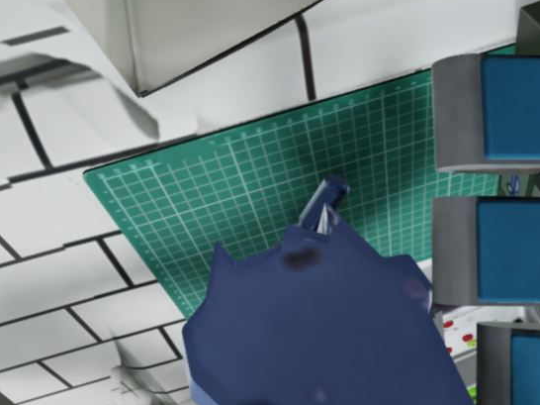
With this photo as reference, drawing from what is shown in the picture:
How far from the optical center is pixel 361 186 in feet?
1.269

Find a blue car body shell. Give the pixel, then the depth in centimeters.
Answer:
[375,365], 14.3 centimeters

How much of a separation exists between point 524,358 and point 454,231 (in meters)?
0.038

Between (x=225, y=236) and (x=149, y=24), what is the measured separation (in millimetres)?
172

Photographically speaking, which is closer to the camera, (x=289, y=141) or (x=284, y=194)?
(x=289, y=141)

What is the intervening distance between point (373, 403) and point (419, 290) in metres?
0.041

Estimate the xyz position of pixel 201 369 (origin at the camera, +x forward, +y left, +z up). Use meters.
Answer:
(0.138, 0.018, -0.043)

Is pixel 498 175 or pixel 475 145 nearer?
pixel 475 145

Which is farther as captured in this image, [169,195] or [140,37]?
[169,195]

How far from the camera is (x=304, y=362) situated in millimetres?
142

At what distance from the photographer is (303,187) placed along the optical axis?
374mm

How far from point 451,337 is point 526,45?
42.5cm

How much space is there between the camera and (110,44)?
253 millimetres

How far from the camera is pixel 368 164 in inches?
14.58

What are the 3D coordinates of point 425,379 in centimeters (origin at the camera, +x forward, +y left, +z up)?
(14.1, -4.2, -4.8)

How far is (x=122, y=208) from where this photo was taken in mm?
352

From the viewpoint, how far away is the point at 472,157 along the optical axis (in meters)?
0.111

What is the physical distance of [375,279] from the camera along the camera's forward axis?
0.163 meters
